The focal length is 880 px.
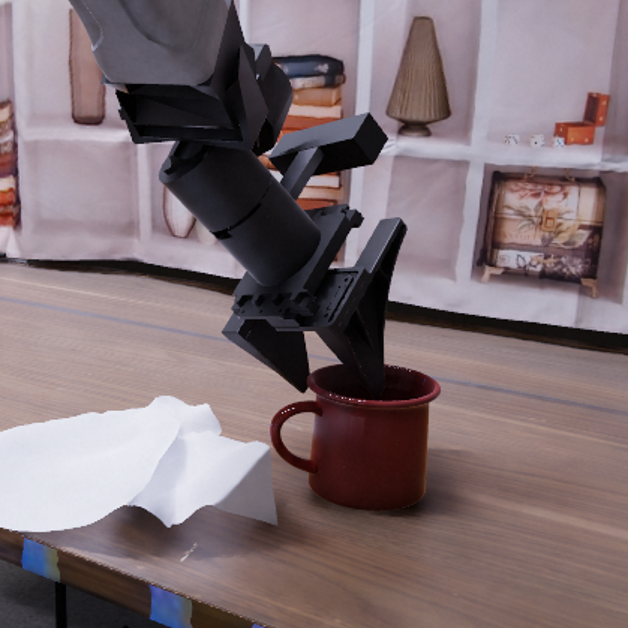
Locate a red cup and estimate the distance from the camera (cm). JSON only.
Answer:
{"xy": [361, 442], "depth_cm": 58.3}

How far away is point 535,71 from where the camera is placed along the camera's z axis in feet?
3.38

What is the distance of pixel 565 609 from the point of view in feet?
1.61

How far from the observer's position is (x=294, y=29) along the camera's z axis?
1.14 meters

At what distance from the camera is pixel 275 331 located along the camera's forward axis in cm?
66.1

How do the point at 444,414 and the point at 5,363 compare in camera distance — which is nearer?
the point at 444,414

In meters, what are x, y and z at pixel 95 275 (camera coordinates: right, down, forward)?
(-0.341, -0.060, 1.353)

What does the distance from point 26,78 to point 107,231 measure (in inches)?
10.18

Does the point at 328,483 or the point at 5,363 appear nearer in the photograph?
the point at 328,483

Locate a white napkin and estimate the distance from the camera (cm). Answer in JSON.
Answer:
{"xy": [98, 462], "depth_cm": 57.7}

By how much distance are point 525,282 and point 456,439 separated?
1.239 feet

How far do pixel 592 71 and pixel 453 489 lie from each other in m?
0.56

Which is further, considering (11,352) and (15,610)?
(15,610)

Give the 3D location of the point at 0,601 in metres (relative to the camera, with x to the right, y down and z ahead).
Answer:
(-0.726, 0.667, 1.983)

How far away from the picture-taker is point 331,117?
113.6 centimetres

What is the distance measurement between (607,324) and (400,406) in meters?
0.53

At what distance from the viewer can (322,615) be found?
1.535 feet

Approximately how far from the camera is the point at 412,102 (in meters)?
1.08

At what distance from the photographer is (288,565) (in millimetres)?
517
